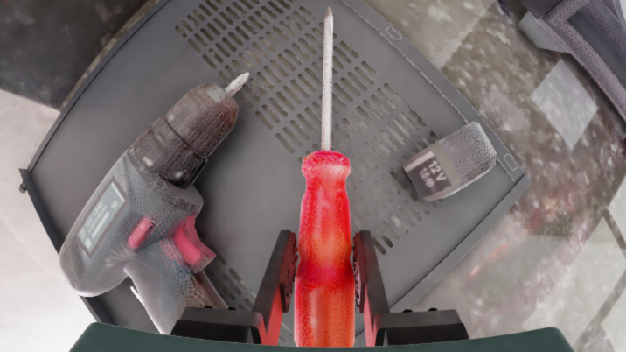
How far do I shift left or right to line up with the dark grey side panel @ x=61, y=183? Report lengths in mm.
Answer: 257 mm to the left
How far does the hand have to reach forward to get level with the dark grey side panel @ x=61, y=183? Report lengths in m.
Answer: 0.078 m
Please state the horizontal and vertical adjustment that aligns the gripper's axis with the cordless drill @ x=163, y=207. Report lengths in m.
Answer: 0.098 m to the left, 0.012 m up
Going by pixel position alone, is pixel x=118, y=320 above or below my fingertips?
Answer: below
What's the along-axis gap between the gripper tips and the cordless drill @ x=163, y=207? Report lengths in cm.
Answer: 2.1 cm
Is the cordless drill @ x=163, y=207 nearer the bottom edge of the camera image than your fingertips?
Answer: no
